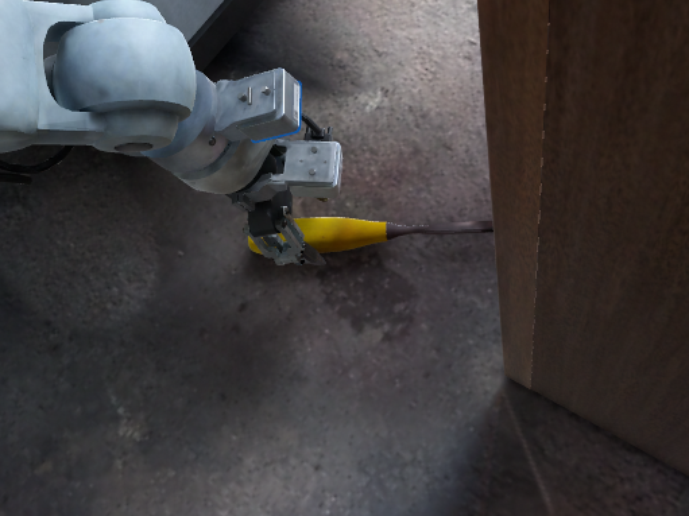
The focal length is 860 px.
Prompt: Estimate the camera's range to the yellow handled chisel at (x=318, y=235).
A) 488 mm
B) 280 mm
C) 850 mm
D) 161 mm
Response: C) 850 mm

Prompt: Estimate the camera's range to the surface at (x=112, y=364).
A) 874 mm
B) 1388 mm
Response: A) 874 mm

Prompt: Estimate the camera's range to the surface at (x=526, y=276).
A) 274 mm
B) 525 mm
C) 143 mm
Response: B) 525 mm

